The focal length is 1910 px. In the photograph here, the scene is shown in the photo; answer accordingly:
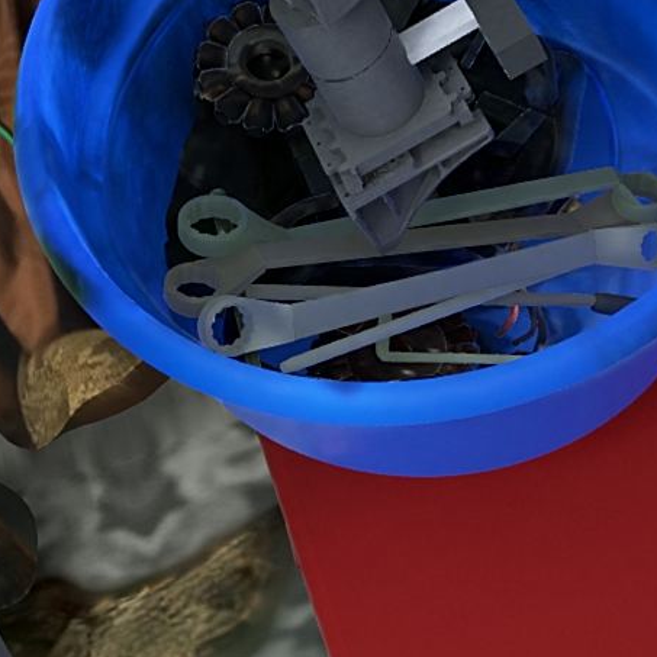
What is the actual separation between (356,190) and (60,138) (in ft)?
0.636

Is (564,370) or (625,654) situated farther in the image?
(625,654)

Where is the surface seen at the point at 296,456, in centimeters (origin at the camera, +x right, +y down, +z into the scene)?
(-2.2, 8.9, 133.6)

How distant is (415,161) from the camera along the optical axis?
1.153 m

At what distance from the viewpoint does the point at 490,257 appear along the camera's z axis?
4.224 feet

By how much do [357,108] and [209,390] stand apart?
0.194 m

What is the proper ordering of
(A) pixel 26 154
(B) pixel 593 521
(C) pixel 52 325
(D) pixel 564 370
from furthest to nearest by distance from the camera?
(C) pixel 52 325 > (B) pixel 593 521 > (A) pixel 26 154 > (D) pixel 564 370

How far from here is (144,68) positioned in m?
1.294

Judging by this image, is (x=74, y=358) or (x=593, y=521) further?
(x=74, y=358)

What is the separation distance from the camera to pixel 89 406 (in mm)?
1515

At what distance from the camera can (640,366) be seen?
1174mm

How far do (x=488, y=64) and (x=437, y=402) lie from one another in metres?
0.391

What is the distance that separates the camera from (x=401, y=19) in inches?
52.10

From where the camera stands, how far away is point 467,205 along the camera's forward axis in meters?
1.275

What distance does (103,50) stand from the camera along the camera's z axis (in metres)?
1.264

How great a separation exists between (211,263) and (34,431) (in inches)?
14.76

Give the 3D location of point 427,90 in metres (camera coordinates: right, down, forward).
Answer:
(0.059, -0.143, 1.148)
